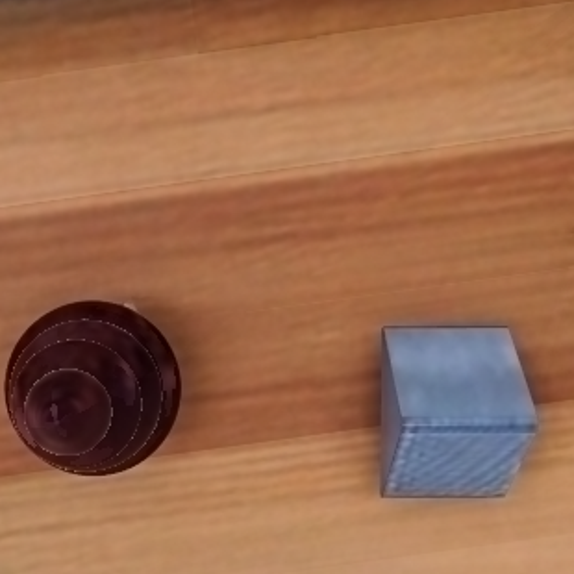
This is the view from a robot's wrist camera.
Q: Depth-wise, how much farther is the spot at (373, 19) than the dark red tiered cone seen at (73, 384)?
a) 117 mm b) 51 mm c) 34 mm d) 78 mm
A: d) 78 mm
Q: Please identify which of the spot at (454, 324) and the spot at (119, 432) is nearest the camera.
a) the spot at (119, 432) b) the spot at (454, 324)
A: a) the spot at (119, 432)
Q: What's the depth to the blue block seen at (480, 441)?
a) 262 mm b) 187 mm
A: b) 187 mm
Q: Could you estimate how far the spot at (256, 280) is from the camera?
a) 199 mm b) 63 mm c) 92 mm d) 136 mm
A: a) 199 mm
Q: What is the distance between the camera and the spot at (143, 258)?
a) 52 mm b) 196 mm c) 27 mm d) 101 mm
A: b) 196 mm
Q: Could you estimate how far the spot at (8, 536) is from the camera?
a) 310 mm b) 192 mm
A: b) 192 mm
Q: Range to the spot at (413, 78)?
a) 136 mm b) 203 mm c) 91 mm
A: b) 203 mm
